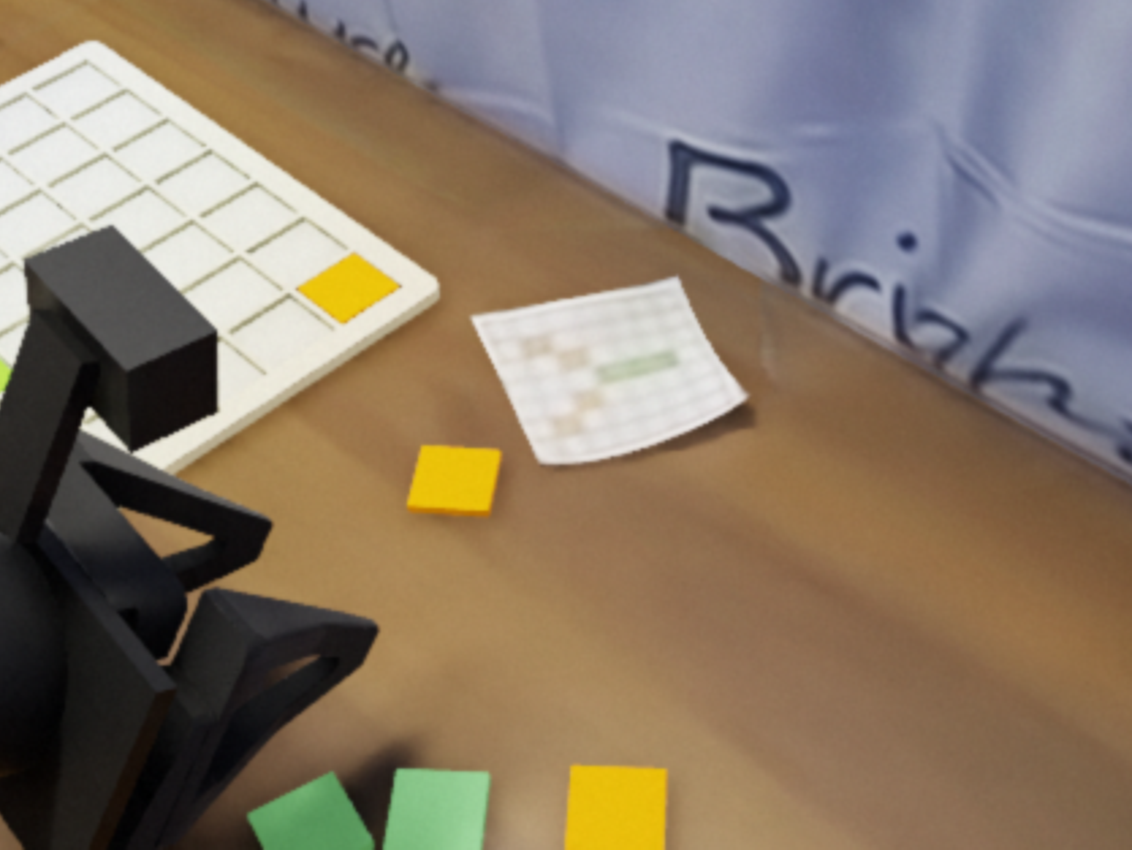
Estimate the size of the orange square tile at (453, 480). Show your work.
True size ~ 2.7 cm
Opposite edges: (412, 478), (496, 483)
Size in the image = sqrt((496 - 412)**2 + (483 - 478)**2) = 84 px
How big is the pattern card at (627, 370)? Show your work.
True size ~ 7.0 cm
Opposite edges: (507, 392), (716, 354)
Size in the image = sqrt((716 - 507)**2 + (392 - 354)**2) = 212 px
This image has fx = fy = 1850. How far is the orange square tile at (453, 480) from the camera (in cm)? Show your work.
Distance = focal length * true size / size in the image = 1850 * 2.7 / 84 = 59.5 cm
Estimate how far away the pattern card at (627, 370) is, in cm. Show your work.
Distance = focal length * true size / size in the image = 1850 * 7.0 / 212 = 61.1 cm
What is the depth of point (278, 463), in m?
0.598
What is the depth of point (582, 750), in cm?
50.9
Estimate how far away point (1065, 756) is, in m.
0.494
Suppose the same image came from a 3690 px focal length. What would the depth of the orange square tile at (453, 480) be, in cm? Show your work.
Distance = focal length * true size / size in the image = 3690 * 2.7 / 84 = 118.6 cm
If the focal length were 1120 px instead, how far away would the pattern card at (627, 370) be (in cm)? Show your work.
Distance = focal length * true size / size in the image = 1120 * 7.0 / 212 = 37.0 cm
